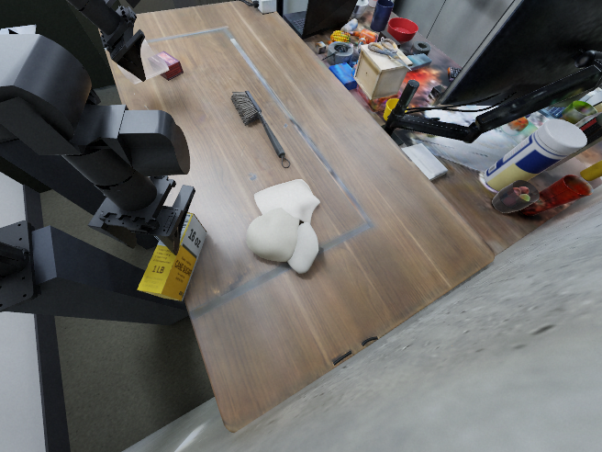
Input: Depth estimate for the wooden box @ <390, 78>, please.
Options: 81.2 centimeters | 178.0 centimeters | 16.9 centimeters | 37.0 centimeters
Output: 81.2 centimeters
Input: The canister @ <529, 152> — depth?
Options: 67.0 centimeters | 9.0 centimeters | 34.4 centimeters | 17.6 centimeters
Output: 67.0 centimeters
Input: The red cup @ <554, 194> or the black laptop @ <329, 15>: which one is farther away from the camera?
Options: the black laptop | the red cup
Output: the black laptop
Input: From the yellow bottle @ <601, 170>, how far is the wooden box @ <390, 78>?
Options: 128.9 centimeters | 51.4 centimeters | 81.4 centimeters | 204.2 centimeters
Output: 81.4 centimeters
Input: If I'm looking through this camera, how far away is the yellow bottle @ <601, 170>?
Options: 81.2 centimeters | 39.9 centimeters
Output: 81.2 centimeters
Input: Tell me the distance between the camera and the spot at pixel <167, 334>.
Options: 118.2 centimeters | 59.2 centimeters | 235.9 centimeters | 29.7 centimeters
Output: 118.2 centimeters
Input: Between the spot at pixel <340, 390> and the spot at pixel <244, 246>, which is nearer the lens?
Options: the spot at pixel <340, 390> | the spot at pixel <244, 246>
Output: the spot at pixel <340, 390>
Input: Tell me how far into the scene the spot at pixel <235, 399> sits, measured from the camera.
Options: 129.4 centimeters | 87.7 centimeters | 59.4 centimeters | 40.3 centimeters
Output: 40.3 centimeters
